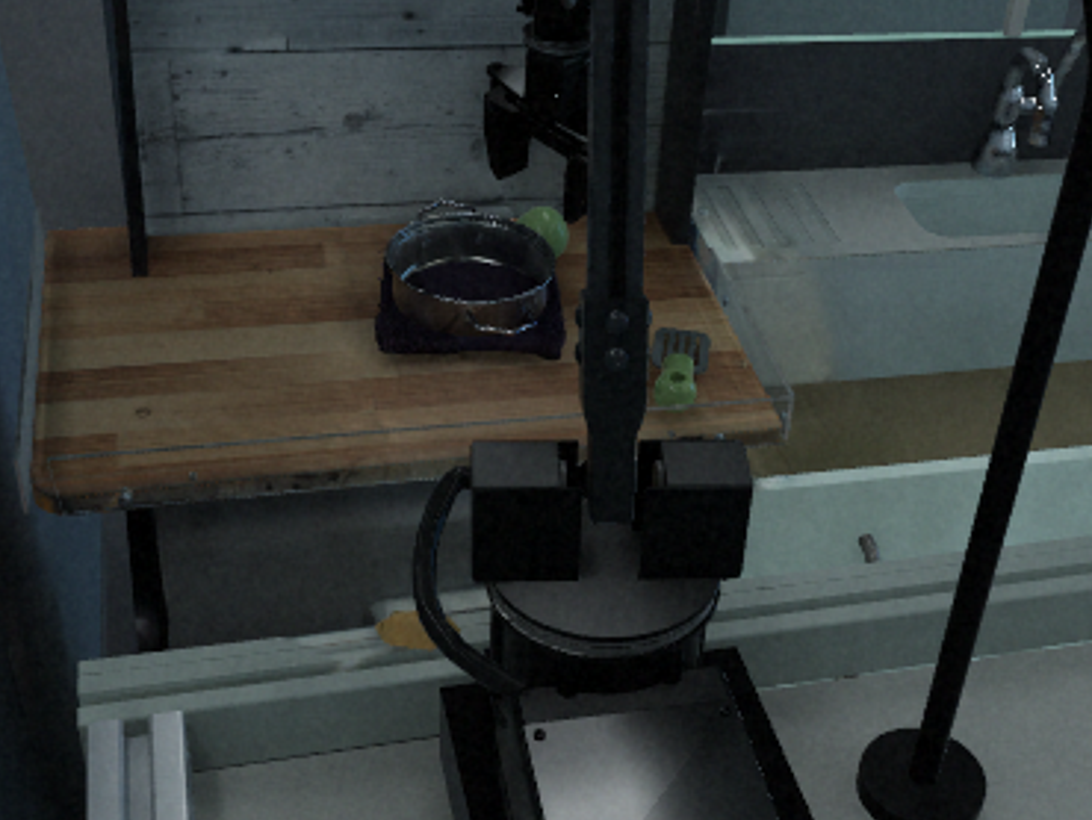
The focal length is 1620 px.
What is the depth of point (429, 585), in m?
0.642
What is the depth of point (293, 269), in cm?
97.8
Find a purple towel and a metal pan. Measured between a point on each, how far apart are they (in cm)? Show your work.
Purple towel: at (405, 337), depth ~ 90.6 cm
Metal pan: at (520, 243), depth ~ 97.1 cm
Gap across the image ~ 8.4 cm
Depth gap = 97.1 - 90.6 = 6.5 cm
Distance = sqrt(gap across the image**2 + depth gap**2) = sqrt(8.4**2 + 6.5**2) = 10.6 cm
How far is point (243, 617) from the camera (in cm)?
90.3
